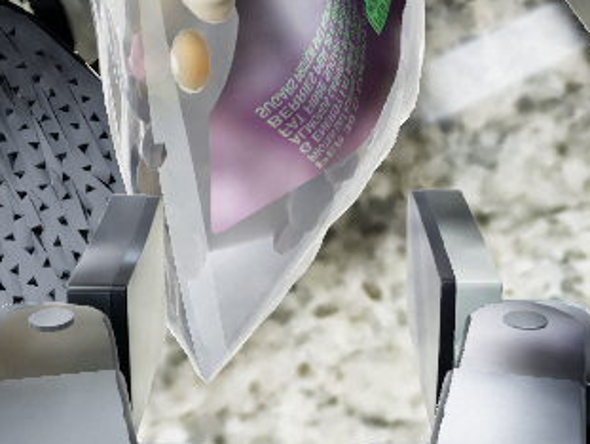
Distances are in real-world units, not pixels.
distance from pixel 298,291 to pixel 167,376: 0.042 m
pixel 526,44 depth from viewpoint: 0.345 m
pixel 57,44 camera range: 0.317 m
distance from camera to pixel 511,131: 0.337 m
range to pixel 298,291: 0.328 m
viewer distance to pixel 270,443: 0.316 m
